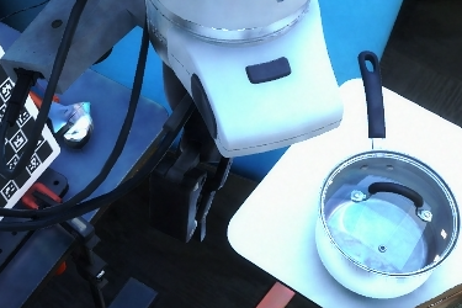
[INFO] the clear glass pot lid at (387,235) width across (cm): 16.8
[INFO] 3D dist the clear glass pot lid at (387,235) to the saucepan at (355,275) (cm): 6.5
